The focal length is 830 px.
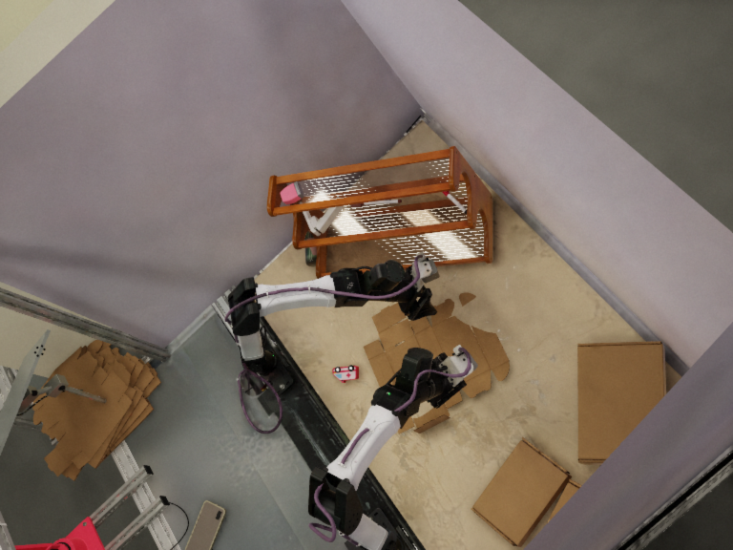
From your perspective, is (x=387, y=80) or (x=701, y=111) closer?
(x=387, y=80)

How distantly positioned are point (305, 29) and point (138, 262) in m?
0.751

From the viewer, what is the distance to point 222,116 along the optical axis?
1.985 meters

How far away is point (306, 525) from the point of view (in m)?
2.095

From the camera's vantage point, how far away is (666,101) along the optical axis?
2847mm

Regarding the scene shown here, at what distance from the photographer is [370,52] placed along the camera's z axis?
2103 millimetres

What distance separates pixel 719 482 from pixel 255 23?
5.610 ft

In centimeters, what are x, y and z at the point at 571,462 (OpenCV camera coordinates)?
(46.4, 42.5, 187.7)

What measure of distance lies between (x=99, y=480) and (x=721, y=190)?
8.513 ft

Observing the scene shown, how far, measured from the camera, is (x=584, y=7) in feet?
10.161

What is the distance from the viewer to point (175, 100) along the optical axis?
188.1cm

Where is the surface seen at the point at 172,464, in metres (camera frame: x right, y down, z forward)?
(-0.545, 0.531, 2.323)

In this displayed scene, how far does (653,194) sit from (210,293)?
175.3 centimetres

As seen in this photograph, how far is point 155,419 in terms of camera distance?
2.396m

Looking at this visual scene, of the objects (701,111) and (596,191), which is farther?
(701,111)

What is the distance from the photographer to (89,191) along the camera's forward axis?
1.940 m

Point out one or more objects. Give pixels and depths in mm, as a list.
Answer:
- flattened cardboard box (133, 427): 2413 mm
- closed brown box (499, 507): 1880 mm
